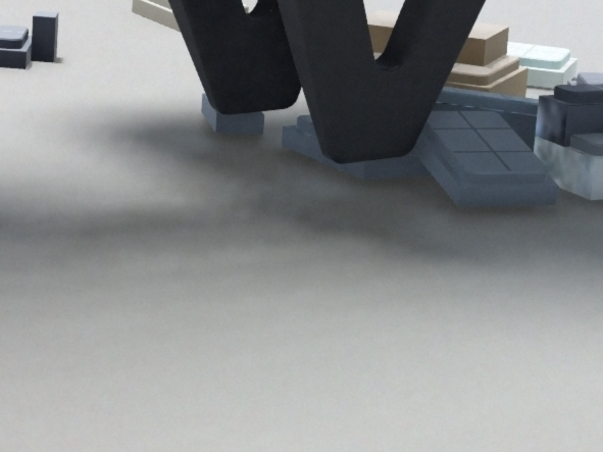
Q1. Quick one: depth of the spot at 212,76?
A1. 42.0 cm.

Q2. depth of the spot at 566,66
A2. 49.0 cm.

Q3. From the camera, how far is the dark rectangular block at pixel 587,101?
A3. 40.7 cm.

